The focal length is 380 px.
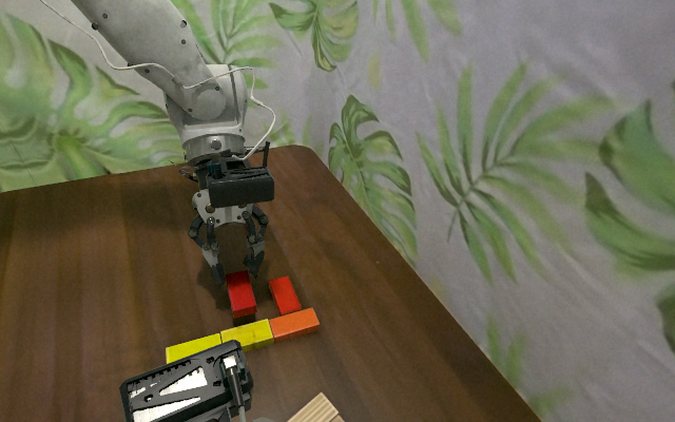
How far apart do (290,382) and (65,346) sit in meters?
0.269

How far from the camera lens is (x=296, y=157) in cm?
81.5

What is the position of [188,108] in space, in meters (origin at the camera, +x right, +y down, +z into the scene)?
(-0.183, -0.126, 0.464)

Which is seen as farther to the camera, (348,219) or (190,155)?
(348,219)

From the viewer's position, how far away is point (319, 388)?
0.435m

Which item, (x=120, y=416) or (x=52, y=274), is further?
(x=52, y=274)

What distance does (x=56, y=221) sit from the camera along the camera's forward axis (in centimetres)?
60.2

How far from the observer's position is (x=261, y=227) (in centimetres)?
50.2

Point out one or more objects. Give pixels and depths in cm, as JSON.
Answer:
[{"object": "red block", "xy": [243, 292], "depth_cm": 47.1}, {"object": "long yellow block", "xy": [264, 336], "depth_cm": 46.4}, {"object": "orange block", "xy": [304, 319], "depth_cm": 48.8}]

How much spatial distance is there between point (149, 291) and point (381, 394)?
13.11 inches

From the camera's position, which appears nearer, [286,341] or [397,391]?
[397,391]

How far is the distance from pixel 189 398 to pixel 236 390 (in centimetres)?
3.4

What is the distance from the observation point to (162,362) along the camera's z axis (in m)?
0.442

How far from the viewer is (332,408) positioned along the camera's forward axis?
405mm

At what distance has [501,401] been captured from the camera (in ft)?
1.456

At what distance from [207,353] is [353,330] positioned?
0.985ft

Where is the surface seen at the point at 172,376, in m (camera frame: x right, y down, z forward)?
(-0.093, 0.093, 0.213)

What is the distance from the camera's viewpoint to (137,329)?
47.0 centimetres
